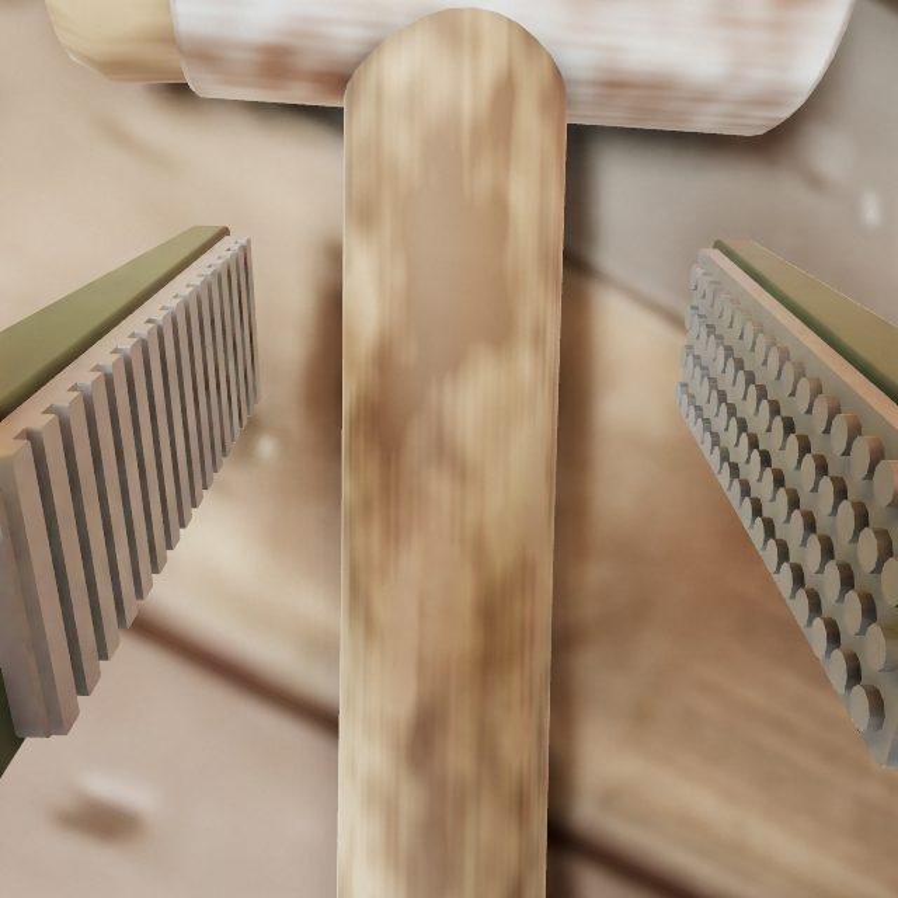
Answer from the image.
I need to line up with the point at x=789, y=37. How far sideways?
4.3 centimeters right.

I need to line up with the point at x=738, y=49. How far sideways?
3.6 centimeters right.

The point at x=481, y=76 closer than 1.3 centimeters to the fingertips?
No.

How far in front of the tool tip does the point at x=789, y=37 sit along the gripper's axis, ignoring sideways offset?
~1.8 centimeters.

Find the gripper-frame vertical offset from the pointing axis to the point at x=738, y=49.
3.3 centimeters up.

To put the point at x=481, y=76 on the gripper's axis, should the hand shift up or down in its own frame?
Up.

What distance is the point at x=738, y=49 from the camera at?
~12.3 centimeters.

